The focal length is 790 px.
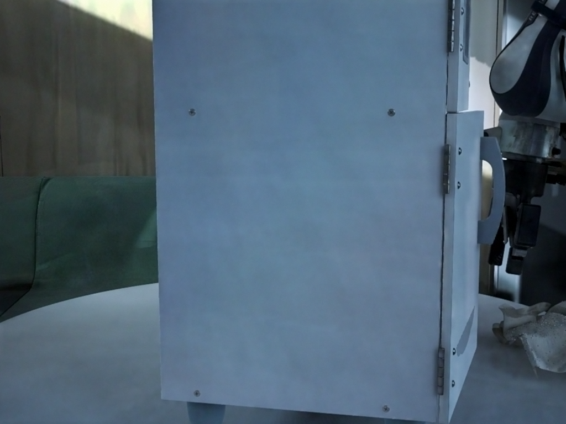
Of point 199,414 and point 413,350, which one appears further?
point 199,414

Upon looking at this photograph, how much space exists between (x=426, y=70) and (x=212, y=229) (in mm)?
254

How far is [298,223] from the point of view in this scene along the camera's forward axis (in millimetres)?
754

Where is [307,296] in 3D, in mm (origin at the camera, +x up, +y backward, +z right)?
(-82, -762, 24)

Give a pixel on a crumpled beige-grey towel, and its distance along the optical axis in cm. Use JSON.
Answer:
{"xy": [552, 334], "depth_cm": 104.6}

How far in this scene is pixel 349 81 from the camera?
0.72 m

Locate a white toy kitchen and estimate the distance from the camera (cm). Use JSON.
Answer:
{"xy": [303, 216], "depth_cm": 75.2}

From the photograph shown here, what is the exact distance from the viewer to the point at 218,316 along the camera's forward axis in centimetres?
78.5

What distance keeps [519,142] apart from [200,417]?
60.3 cm

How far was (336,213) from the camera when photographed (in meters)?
0.74

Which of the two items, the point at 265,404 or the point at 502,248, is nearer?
the point at 265,404

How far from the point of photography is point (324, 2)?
2.361 ft

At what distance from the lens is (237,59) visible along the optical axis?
2.443 feet

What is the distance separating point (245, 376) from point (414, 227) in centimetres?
22.7

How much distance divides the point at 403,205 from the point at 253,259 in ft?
0.51

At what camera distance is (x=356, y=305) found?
75.3 centimetres

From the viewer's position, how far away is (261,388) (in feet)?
2.58

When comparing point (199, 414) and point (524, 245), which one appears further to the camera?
point (524, 245)

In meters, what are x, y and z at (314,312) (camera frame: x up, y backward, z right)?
(-0.097, -0.763, 0.031)
